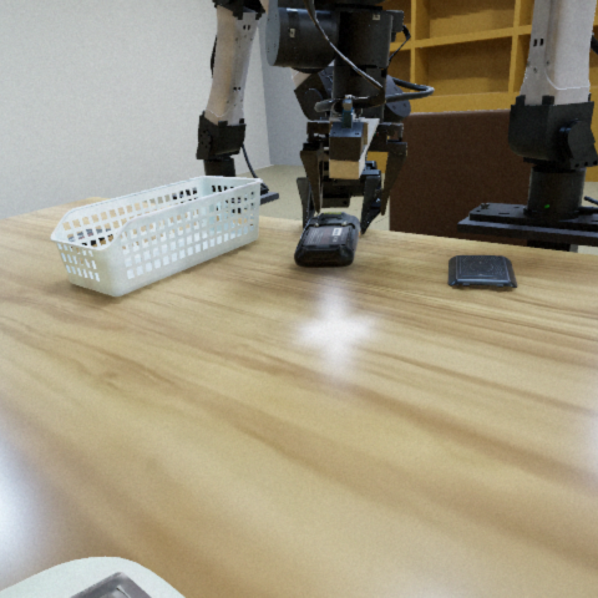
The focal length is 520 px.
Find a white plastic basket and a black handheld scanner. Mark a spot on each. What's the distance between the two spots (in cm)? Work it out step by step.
White plastic basket: at (188, 246), depth ≈ 62.5 cm
Black handheld scanner: at (305, 253), depth ≈ 58.6 cm
Offset in the image plane ≈ 14.0 cm
Depth offset = 62.5 - 58.6 = 3.9 cm
Distance = √(offset in the image plane² + depth offset²) = √(14.0² + 3.9²) = 14.5 cm
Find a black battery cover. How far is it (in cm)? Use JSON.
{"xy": [493, 272], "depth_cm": 51.4}
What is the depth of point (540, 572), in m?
0.220
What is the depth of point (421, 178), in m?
1.278
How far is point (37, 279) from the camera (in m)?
0.653
